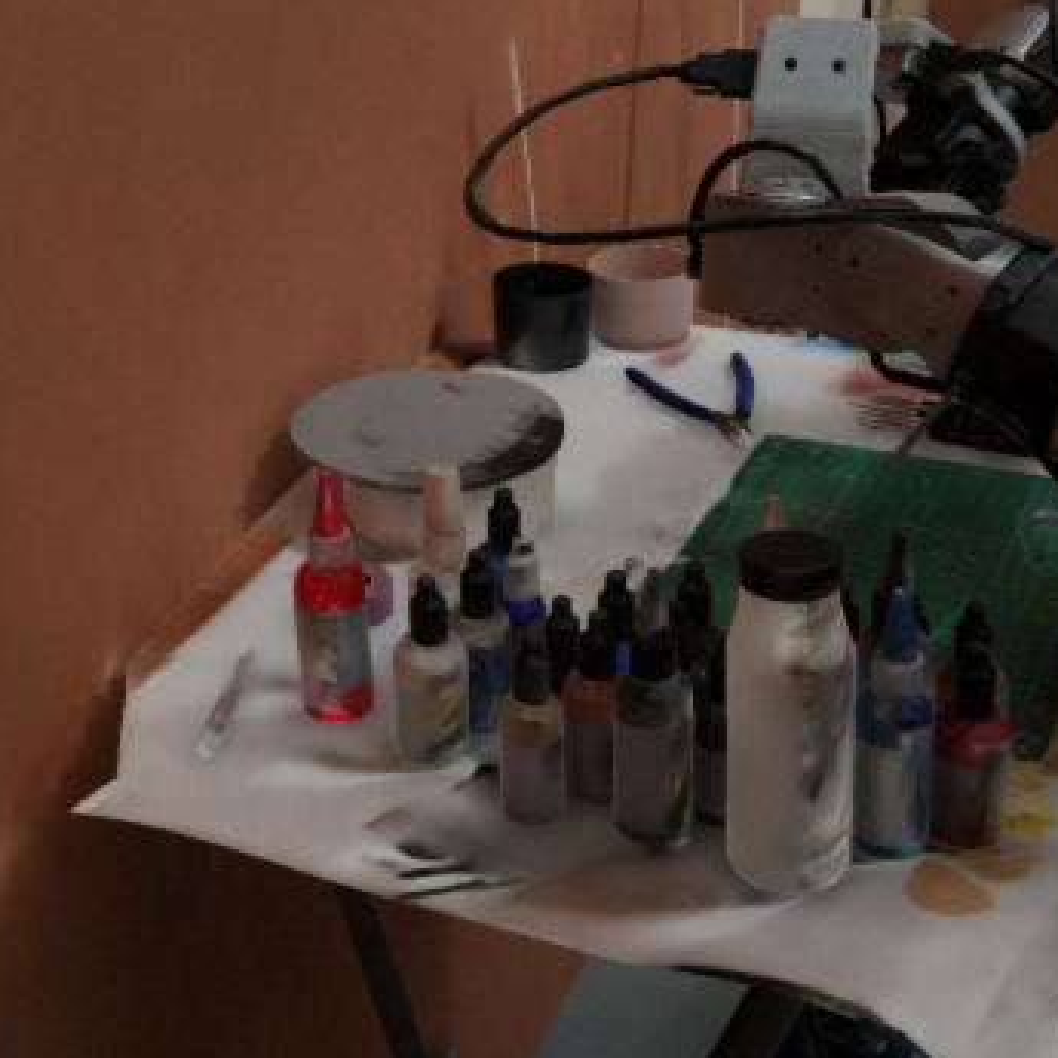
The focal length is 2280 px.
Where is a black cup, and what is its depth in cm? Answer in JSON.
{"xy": [559, 299], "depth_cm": 145.9}
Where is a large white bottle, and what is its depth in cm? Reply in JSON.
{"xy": [771, 847], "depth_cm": 94.6}
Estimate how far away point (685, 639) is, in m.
1.00
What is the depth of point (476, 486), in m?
1.22
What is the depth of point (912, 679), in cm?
94.8
